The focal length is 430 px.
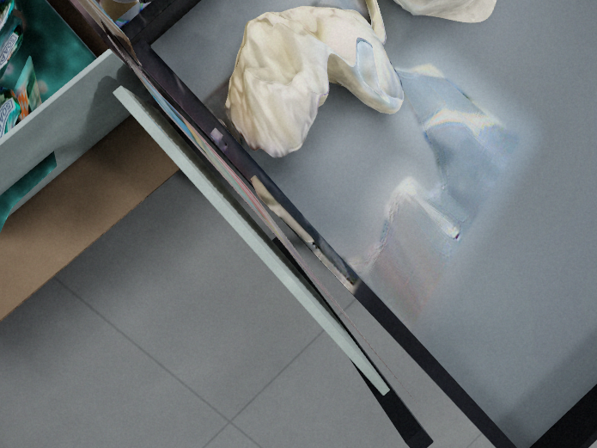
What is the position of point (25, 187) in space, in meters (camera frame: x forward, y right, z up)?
(0.548, -0.353, 0.047)

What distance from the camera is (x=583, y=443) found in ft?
2.70

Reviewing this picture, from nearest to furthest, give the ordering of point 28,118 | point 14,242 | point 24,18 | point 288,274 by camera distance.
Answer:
point 28,118
point 288,274
point 24,18
point 14,242

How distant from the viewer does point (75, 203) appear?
742 millimetres

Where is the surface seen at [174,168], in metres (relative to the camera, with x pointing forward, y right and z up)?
(0.767, -0.222, 0.099)

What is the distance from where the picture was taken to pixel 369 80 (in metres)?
0.59

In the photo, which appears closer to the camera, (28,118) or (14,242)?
(28,118)

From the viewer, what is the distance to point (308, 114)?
1.902 feet

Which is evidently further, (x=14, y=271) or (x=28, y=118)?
(x=14, y=271)

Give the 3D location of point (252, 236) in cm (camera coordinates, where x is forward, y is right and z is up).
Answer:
(49.0, -5.2, -1.5)

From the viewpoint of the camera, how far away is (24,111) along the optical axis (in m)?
0.54

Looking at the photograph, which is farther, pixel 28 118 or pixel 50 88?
pixel 50 88

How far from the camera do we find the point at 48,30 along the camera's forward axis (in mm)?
562

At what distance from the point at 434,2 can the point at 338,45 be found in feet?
0.49

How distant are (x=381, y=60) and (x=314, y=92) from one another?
11.9 cm

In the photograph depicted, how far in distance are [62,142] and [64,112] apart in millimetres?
122

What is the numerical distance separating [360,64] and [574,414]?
2.641 feet

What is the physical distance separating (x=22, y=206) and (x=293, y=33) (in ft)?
1.77

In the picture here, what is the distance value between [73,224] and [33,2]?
1.160 ft

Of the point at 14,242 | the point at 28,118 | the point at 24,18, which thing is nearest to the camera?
the point at 28,118

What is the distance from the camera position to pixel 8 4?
49.5 cm

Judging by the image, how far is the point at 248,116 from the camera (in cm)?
58.6

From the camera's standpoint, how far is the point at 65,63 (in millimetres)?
573
